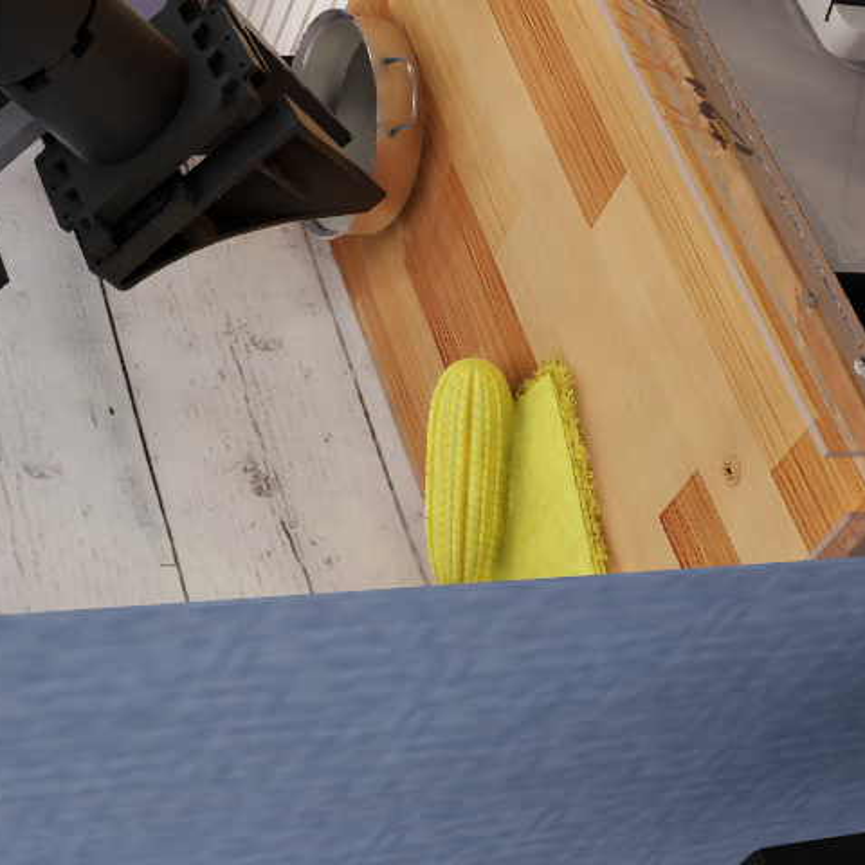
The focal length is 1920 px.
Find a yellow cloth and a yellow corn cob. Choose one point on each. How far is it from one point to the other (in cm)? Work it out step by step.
Yellow cloth: at (563, 521), depth ≈ 71.8 cm
Yellow corn cob: at (455, 435), depth ≈ 73.5 cm
Gap in the image plane ≈ 5.2 cm
Depth gap = 73.5 − 71.8 = 1.7 cm
Total distance = √(gap in the image plane² + depth gap²) = √(5.2² + 1.7²) = 5.5 cm
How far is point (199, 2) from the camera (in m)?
0.772
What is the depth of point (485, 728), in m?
0.537
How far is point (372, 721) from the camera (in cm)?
51.0
